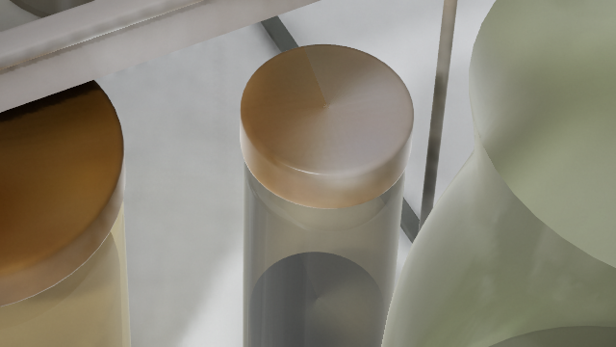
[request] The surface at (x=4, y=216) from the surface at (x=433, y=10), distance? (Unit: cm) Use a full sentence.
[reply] distance from the surface at (x=4, y=216) to the surface at (x=433, y=10) is roughly 27.5 cm
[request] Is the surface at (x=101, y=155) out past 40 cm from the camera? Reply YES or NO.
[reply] YES
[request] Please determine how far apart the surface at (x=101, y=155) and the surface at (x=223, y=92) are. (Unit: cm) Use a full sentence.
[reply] Going straight from the surface at (x=101, y=155) to the surface at (x=223, y=92) covers 18.8 cm.
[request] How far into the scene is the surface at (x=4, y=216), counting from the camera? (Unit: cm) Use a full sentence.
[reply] Along the camera's viewing axis, the surface at (x=4, y=216) is 54.9 cm out.
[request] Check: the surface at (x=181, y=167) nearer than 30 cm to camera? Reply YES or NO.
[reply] NO
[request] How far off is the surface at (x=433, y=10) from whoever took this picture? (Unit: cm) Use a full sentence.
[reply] The distance between the lens and the surface at (x=433, y=10) is 77.8 cm.
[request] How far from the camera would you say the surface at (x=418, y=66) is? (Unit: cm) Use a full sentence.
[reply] The distance from the camera to the surface at (x=418, y=66) comes out to 75.9 cm.
